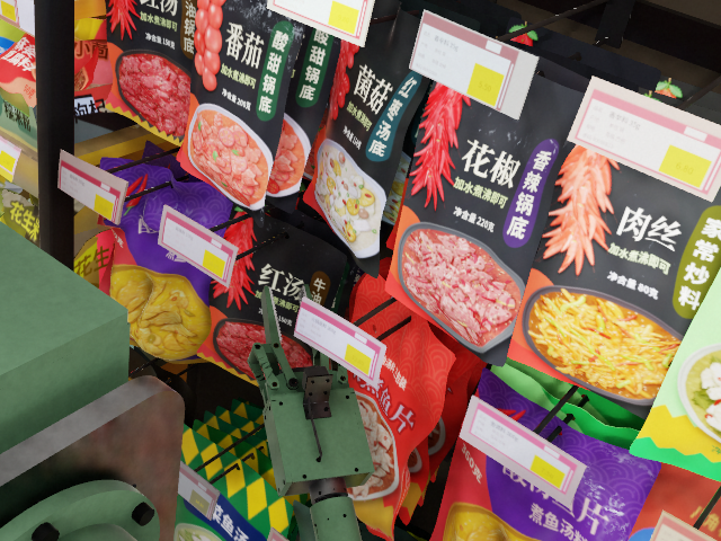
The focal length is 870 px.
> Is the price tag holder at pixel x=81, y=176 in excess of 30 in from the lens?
yes
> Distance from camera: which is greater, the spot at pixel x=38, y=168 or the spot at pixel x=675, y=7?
the spot at pixel x=38, y=168
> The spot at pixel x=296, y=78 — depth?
34.9 in
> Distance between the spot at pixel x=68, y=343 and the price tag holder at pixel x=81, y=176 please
22.5 in
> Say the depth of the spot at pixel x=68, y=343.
16.2 in
